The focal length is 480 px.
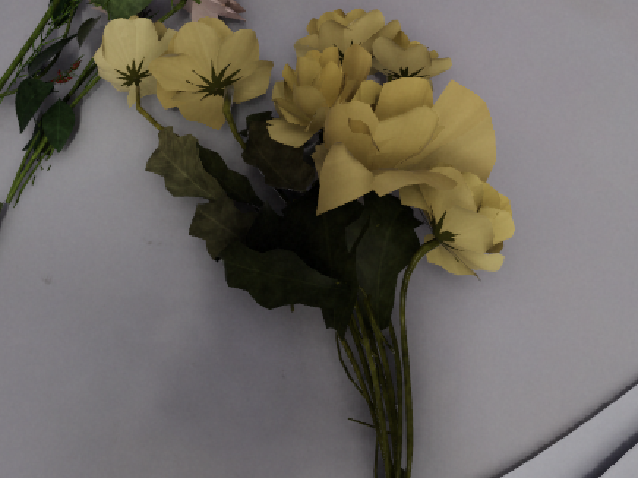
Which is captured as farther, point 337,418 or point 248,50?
point 248,50

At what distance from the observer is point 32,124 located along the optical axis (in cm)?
27.5

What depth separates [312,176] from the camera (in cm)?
20.4

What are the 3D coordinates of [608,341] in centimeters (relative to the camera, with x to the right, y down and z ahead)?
(14.7, 5.5, 21.2)

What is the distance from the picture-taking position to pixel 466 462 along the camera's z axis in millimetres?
193

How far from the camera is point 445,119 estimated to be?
18.2 centimetres

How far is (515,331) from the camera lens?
0.713 feet

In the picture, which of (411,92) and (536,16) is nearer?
(411,92)

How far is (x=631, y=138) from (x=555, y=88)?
62 millimetres

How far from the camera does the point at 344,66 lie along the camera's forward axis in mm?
219

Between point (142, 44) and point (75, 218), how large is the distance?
4.16 inches

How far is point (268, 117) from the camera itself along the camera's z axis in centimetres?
25.1

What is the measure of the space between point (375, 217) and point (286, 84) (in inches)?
3.47

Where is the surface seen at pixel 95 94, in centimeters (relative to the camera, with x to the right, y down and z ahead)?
(-14.8, -9.3, 28.3)

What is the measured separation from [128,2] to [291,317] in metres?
0.231

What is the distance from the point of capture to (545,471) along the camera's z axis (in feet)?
0.614

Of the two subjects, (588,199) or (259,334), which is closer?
(259,334)
